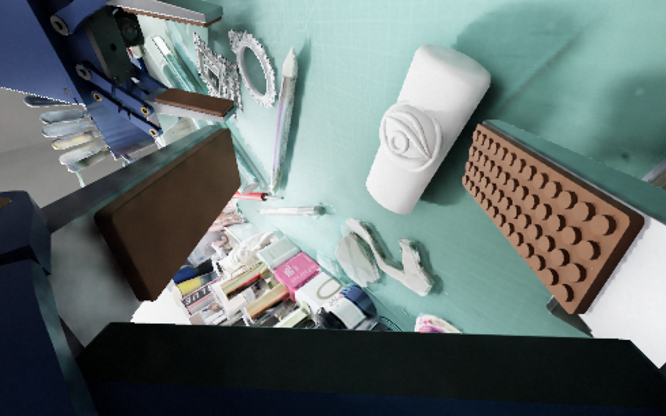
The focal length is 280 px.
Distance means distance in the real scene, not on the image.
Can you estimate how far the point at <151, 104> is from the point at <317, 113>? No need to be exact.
Estimated: 14 cm.
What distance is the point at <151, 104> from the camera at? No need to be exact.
The depth is 21 cm.
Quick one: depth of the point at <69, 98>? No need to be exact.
I'd say 21 cm.
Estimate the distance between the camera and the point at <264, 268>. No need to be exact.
It's about 27 cm away.
